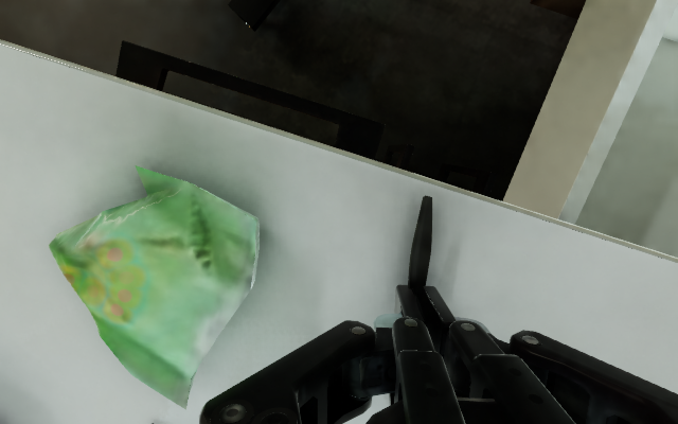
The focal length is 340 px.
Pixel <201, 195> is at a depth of 14.6 cm.
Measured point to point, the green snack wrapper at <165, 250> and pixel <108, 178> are 5.7 cm apart.
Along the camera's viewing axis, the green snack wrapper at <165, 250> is 14.5 cm out.
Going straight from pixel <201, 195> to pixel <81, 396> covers 15.0 cm.
